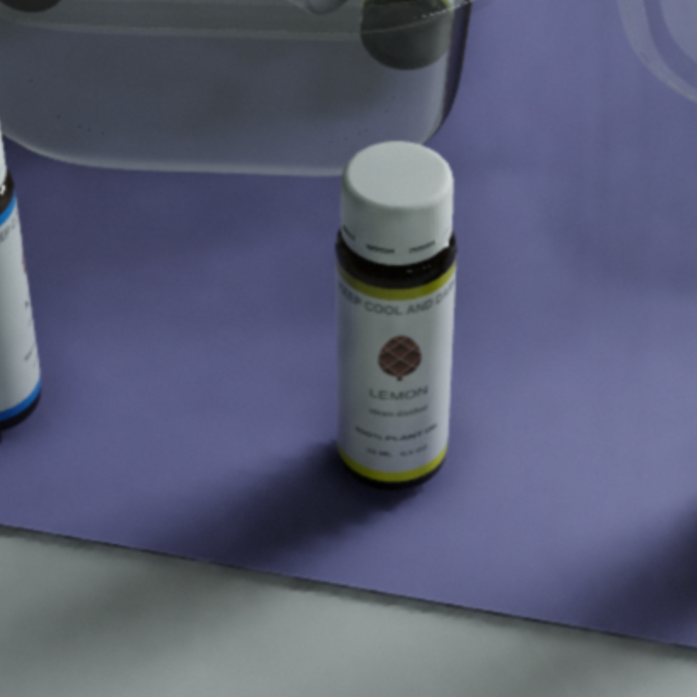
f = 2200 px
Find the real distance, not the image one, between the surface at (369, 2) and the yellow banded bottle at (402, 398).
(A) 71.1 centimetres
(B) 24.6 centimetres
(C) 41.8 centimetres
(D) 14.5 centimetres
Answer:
(D) 14.5 centimetres
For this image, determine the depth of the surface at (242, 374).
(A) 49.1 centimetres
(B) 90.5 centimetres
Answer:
(A) 49.1 centimetres
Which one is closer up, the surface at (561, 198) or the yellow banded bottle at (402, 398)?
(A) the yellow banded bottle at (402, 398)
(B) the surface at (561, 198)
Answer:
(A) the yellow banded bottle at (402, 398)
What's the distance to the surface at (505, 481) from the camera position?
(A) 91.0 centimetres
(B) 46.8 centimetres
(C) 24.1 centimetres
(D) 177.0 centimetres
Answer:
(B) 46.8 centimetres
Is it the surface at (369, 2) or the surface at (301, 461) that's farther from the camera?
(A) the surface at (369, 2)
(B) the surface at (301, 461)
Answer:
(A) the surface at (369, 2)
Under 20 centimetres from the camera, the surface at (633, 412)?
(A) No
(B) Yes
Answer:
(A) No
